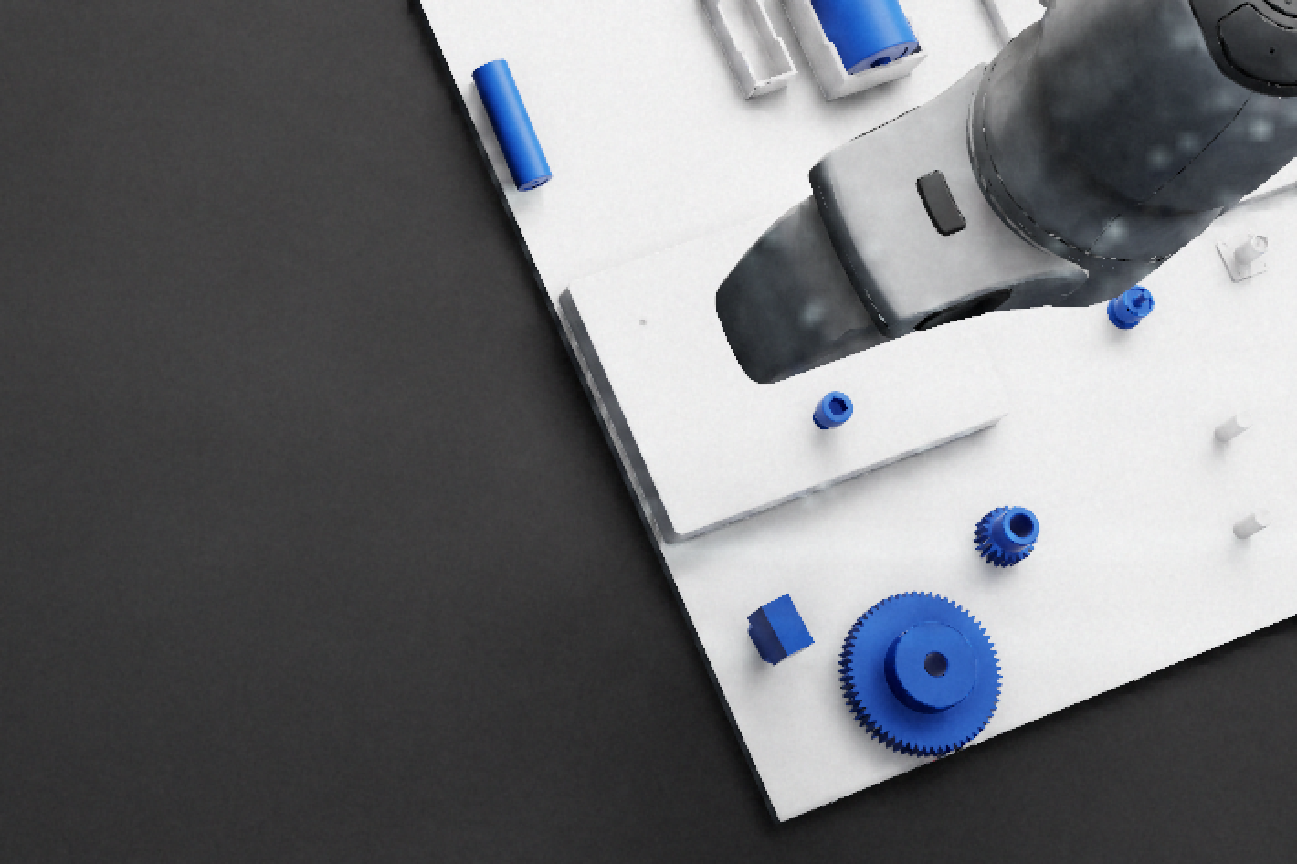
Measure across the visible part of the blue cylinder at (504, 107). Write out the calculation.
Actual span ≈ 5.2 cm
Edge pixels: (486, 62), (537, 187)
Span in pixels = √((537 − 486)² + (187 − 62)²) = 135 px
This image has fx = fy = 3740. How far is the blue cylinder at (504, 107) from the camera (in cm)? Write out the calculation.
Depth = focal length × actual span ÷ span in pixels = 3740 × 5.2 ÷ 135 = 144.1 cm
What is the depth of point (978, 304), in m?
1.224
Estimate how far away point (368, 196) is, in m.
1.420
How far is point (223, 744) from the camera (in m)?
1.347
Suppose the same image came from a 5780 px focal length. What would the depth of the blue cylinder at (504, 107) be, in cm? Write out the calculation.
Depth = focal length × actual span ÷ span in pixels = 5780 × 5.2 ÷ 135 = 222.6 cm
